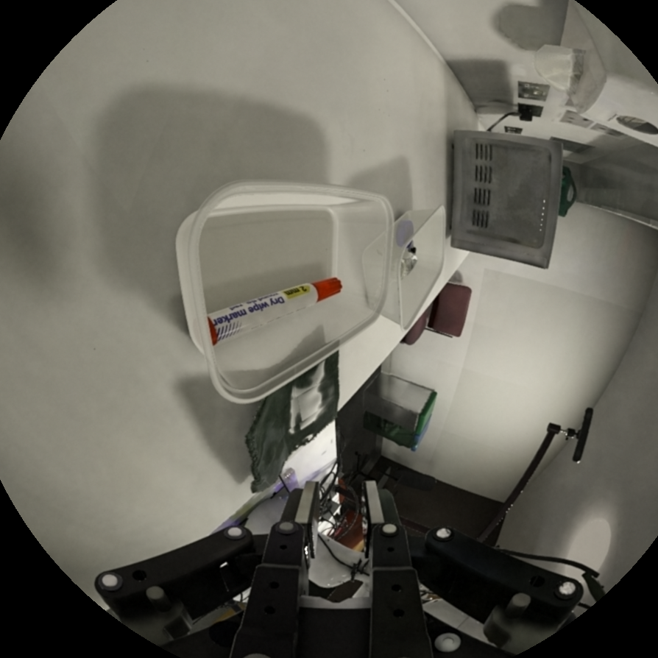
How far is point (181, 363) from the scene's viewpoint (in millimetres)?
150

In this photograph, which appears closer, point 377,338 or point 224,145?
point 224,145

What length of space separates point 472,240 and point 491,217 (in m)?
0.073

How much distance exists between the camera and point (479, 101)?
52.1 cm

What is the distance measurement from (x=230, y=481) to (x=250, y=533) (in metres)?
0.172

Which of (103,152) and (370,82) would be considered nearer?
(103,152)

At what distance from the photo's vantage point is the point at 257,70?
11.1cm

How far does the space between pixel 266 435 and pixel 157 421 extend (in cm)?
9.2

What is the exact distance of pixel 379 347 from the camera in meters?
0.397

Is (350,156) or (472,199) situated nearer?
(350,156)

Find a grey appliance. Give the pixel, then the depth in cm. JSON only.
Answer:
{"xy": [501, 207], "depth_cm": 43.0}

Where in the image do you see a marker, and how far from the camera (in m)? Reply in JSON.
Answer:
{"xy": [291, 298], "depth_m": 0.188}

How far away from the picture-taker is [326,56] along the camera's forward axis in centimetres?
14.1

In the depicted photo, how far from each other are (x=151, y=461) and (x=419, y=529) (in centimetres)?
85.3

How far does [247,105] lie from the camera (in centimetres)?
12.1

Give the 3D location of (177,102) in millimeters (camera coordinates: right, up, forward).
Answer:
(-85, 118, 88)

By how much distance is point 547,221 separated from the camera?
14.85 inches

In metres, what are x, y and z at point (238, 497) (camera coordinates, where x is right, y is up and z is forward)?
(-0.095, -0.175, 0.226)

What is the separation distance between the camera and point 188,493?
172 mm
